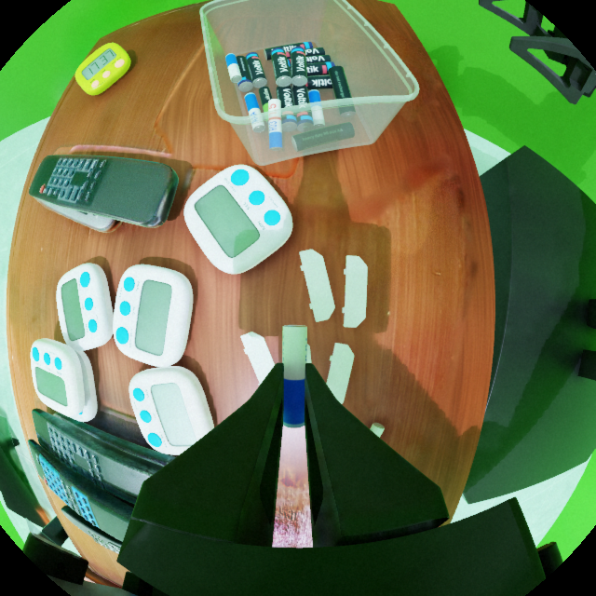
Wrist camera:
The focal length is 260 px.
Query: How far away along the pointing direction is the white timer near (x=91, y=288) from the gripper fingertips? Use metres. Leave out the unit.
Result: 0.07
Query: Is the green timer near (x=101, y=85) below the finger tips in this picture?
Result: no
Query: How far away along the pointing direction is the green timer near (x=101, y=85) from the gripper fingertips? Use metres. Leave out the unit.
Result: 0.19
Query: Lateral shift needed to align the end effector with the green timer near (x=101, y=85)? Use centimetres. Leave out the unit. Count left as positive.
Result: 24
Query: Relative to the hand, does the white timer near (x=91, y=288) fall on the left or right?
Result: left
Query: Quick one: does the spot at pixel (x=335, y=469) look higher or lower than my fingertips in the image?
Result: lower
